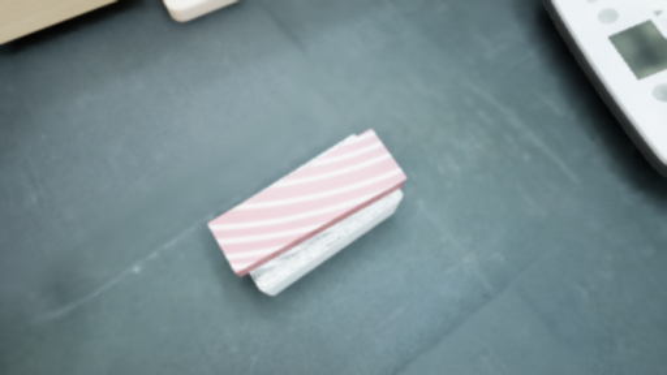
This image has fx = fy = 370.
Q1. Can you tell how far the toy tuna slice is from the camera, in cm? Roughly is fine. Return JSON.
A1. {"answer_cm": 14}

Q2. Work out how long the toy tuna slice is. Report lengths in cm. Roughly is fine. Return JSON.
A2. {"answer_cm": 7}

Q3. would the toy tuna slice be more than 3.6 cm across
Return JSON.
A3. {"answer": false}

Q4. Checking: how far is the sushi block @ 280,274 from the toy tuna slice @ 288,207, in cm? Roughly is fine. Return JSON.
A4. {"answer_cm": 3}

